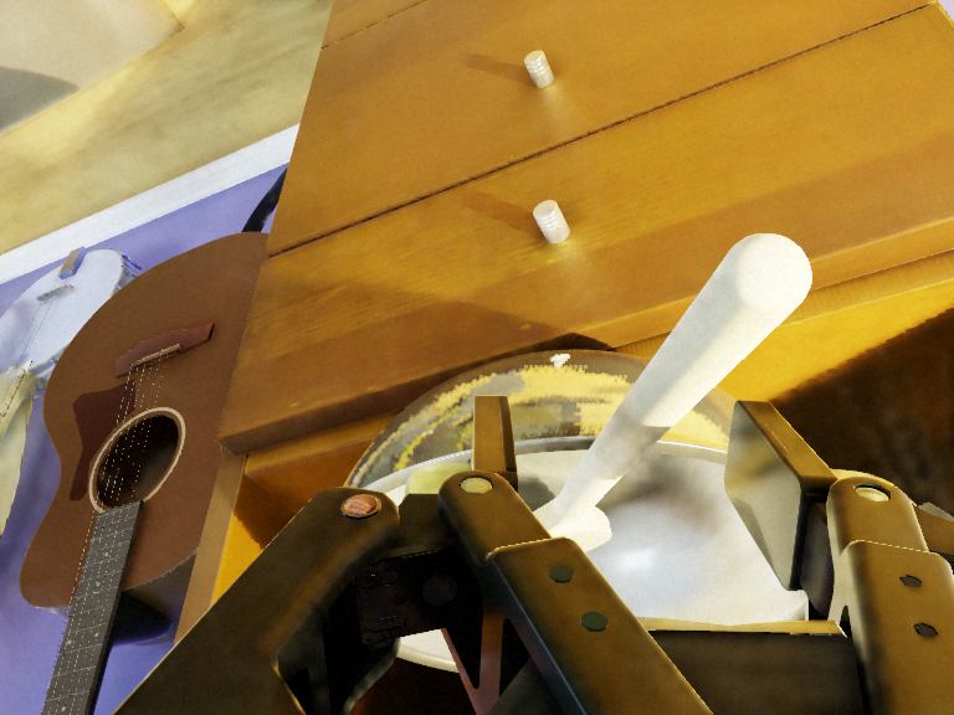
On the wrist cam picture, the point at (218, 494) is away from where the fingers aim, vertically, by 0.114 m down.
To point right at the point at (421, 68), I need to shift 0.064 m left and 0.071 m up.
Depth-wise, along the approach, the point at (426, 252) lies in front of the fingers by 0.225 m.
With respect to the gripper tips, the lateral displacement of the point at (218, 494) is 0.150 m left.
The horizontal offset in the image from the tool tip to the point at (426, 252) is 0.054 m left.
Counting only the direction the gripper points, the point at (421, 68) is ahead of the jaw tips by 0.383 m.
